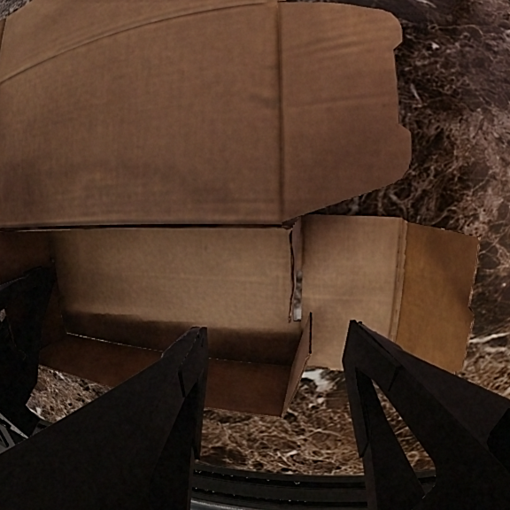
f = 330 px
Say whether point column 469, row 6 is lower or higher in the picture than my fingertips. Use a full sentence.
Point column 469, row 6 is higher in the picture.
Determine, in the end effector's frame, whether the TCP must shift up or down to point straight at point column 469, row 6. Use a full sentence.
To aim directly at point column 469, row 6, the end effector must shift, in its own frame, up.
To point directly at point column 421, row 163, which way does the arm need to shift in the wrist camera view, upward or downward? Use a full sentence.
From the wrist cam's viewpoint, getting the tool on point column 421, row 163 means going up.
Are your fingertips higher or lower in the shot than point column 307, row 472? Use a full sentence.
The fingertips are higher in the shot.
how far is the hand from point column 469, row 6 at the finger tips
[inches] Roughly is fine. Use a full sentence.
From the fingertips, the distance to point column 469, row 6 comes to 8 in.
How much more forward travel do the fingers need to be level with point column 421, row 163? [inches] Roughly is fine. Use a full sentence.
The remaining forward travel before the fingers are even with point column 421, row 163 is 3 in.
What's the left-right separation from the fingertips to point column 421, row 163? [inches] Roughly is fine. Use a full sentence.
The lateral offset of point column 421, row 163 from the gripper fingertips is 3 in right.
